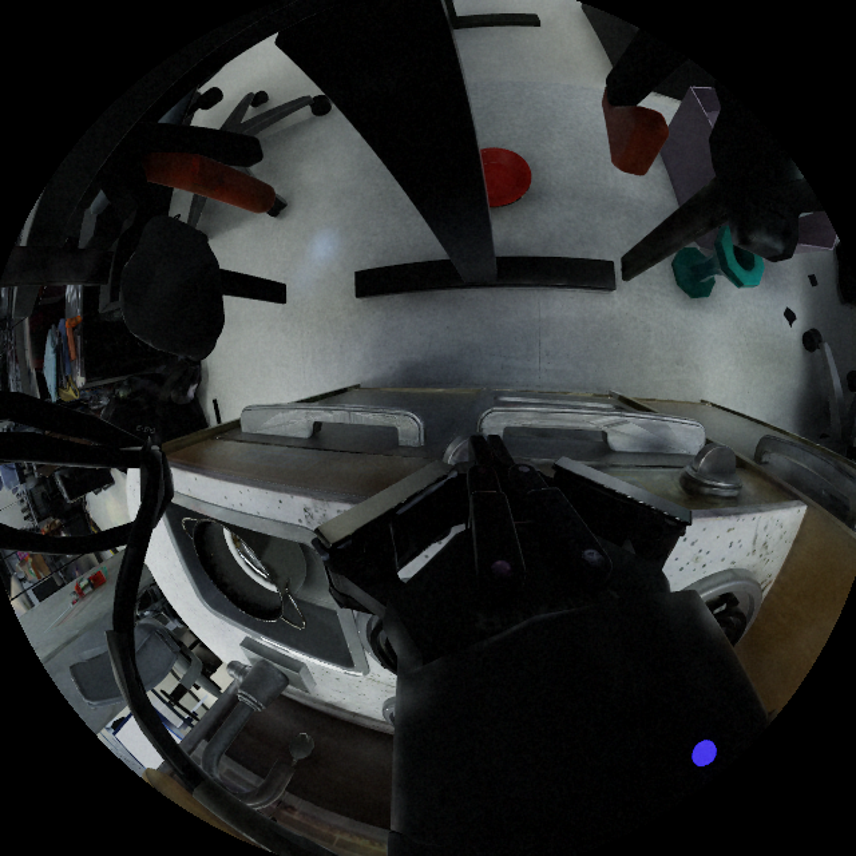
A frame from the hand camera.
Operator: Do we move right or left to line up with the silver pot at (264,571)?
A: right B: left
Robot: B
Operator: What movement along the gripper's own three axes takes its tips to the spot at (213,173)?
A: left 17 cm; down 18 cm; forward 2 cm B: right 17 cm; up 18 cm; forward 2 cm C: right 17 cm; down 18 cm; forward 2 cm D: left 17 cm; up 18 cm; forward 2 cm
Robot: D
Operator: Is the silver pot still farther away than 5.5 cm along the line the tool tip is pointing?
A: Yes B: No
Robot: A
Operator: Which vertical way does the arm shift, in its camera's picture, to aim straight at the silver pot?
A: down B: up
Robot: A
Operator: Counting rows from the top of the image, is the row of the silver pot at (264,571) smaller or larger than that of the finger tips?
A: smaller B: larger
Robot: B
